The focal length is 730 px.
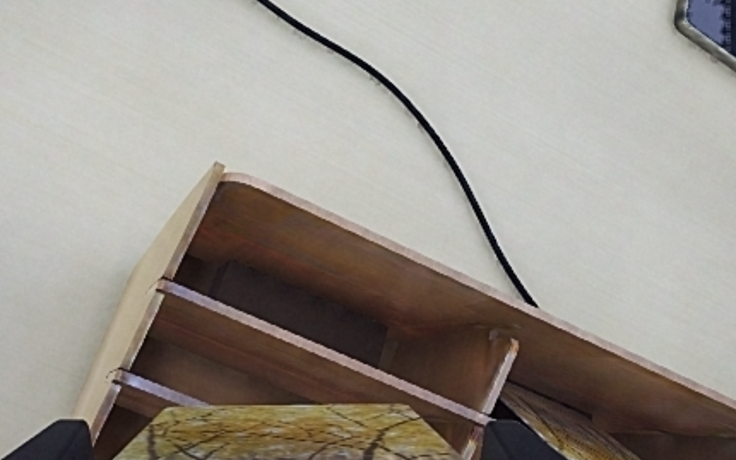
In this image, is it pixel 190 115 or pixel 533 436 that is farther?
pixel 190 115

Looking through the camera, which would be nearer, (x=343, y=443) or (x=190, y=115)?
(x=343, y=443)

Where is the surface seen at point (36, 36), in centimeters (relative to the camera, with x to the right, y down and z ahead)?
(-14.2, -8.3, 29.7)

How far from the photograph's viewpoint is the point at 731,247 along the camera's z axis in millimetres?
454

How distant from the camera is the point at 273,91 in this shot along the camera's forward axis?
1.123ft

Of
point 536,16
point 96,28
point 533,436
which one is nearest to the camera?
point 533,436

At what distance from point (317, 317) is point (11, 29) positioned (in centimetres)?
18.2

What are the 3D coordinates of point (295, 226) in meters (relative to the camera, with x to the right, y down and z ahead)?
(-0.020, -0.001, 0.198)

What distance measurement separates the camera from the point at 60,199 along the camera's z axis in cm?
28.6

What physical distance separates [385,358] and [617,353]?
0.089 metres

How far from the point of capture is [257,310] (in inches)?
9.45

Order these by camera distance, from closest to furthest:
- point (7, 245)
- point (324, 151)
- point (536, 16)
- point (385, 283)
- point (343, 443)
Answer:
point (343, 443) < point (385, 283) < point (7, 245) < point (324, 151) < point (536, 16)

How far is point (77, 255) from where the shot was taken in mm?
284

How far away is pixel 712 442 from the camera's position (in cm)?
26.7

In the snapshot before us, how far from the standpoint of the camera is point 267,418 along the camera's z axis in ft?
0.488

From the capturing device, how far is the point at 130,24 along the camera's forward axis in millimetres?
318

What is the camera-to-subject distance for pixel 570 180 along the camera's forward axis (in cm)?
41.2

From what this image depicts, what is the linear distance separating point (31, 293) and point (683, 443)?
0.247m

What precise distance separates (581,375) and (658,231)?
0.694 ft

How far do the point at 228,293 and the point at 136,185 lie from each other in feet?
0.303

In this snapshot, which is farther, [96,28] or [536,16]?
[536,16]

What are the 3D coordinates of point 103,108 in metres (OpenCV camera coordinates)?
(-0.114, -0.052, 0.303)

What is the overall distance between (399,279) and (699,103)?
0.342 metres
